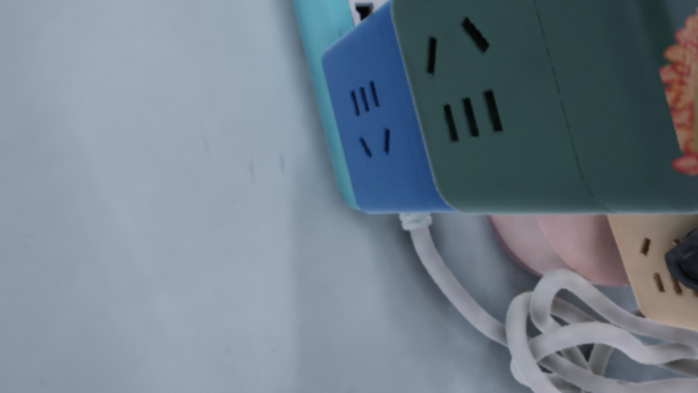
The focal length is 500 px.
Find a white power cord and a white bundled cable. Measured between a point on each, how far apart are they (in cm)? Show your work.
White power cord: at (447, 281), depth ≈ 20.0 cm
White bundled cable: at (557, 337), depth ≈ 19.3 cm
Offset in the image plane ≈ 4.5 cm
Depth offset = 20.0 − 19.3 = 0.7 cm
Total distance = √(offset in the image plane² + depth offset²) = √(4.5² + 0.7²) = 4.6 cm
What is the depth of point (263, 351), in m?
0.187
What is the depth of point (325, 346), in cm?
19.7
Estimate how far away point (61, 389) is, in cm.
16.2
